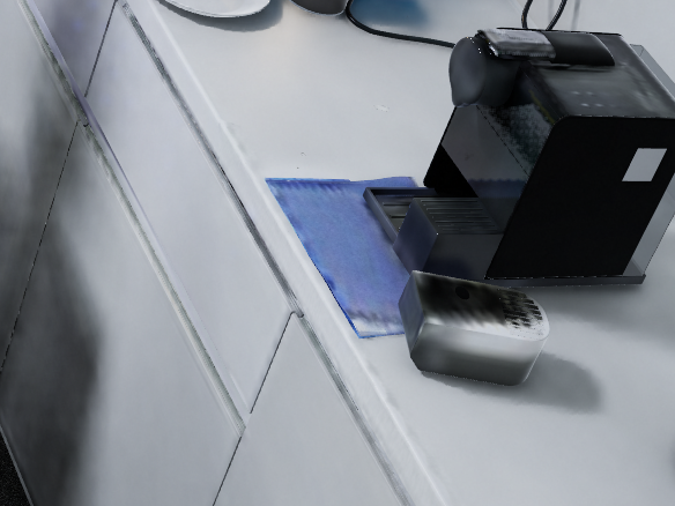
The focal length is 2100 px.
Q: distance between the cabinet door at (99, 364) and the drip box at (428, 303) in centimetres? No need to be exact. Say it as you would aloud.
Answer:
Seventy-two centimetres
Which of pixel (54, 289) and the drip box at (428, 303) is at the greater distance from the camera?
Answer:
Pixel (54, 289)
Estimate how far from the lens the coffee machine at (608, 177) is. Give it in centimetres. No need to be exact. Say it as you would aloud.
Answer:
Two hundred thirty centimetres
Give me the depth of the drawer at (184, 171). Give it in centimetres. No need to be exact. Say it as you would aloud.
Answer:
Two hundred fifty-three centimetres
Find the depth of the cabinet door at (99, 364). Give it in centimetres. No need to be exact. Say it as you would aloud.
Answer:
Two hundred seventy-five centimetres
The coffee machine at (608, 177) from the drawer at (184, 171), distance in centimetres? No need to be exact. Say it as you would aloud.
Answer:
Fifty-four centimetres
How far is pixel (525, 157) from pixel (117, 133) in centimetres? No need to be exact. Say it as you would aloud.
Answer:
Sixty-six centimetres
